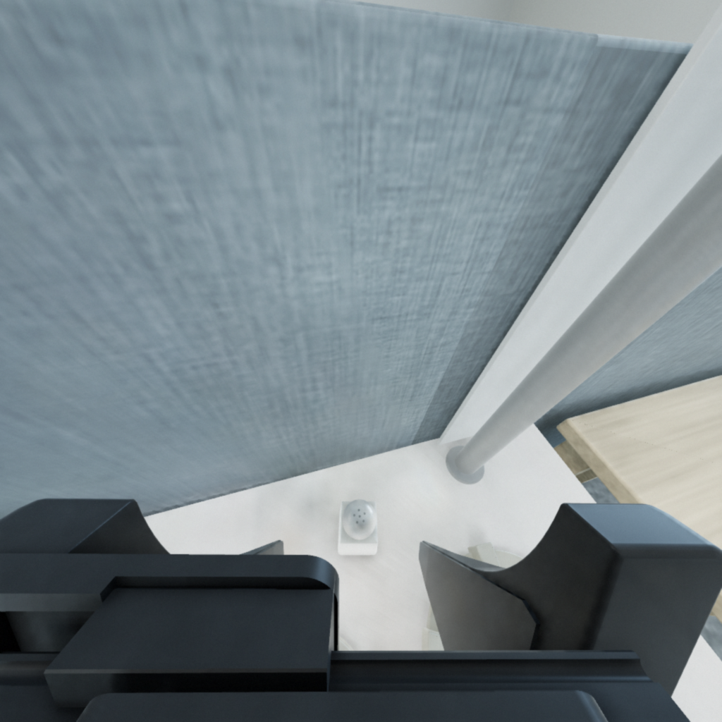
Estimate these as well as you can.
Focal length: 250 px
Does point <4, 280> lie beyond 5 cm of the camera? yes
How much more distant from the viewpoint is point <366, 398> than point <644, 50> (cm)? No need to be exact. 11 cm
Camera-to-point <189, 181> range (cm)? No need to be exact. 7 cm
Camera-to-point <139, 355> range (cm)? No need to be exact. 11 cm
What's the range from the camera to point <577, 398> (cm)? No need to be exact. 31 cm
